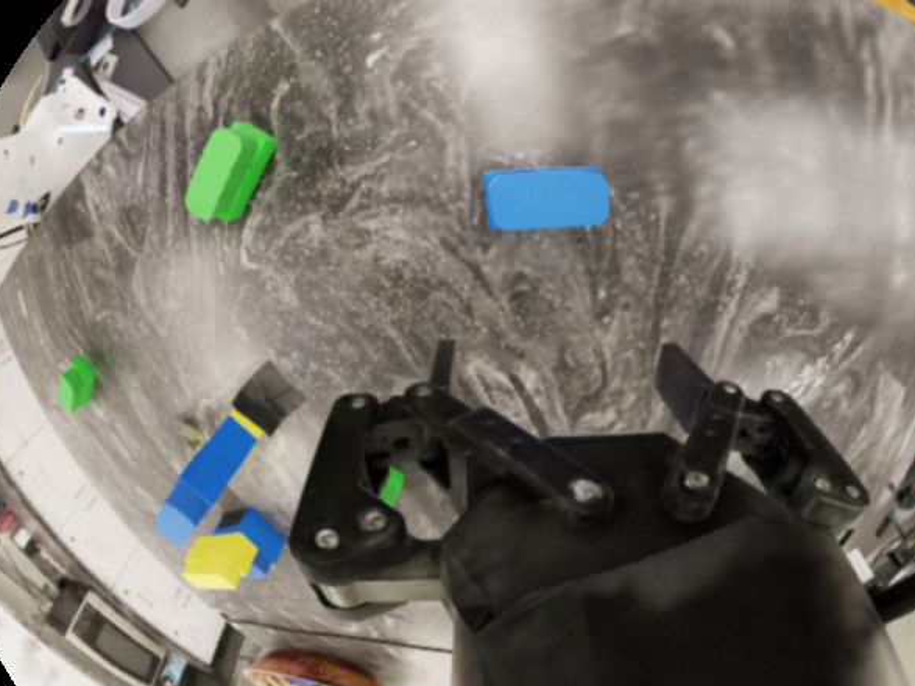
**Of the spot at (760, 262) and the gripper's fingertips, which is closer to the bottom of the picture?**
The gripper's fingertips.

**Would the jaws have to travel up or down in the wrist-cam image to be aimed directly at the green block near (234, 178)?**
Up.

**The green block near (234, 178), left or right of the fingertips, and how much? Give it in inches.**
7.4 in to the left.

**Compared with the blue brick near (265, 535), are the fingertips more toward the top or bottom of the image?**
Top.

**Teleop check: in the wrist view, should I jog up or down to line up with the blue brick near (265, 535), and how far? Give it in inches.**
10.8 in down.

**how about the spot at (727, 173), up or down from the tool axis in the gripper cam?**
Up.

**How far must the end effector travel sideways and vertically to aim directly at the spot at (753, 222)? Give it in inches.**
6.6 in to the right, 2.3 in up.

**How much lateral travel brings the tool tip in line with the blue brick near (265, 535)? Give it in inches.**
11.3 in to the left.

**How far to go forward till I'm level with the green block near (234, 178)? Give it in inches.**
2.8 in.

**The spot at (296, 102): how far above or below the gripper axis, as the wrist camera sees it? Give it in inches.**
5.3 in up.

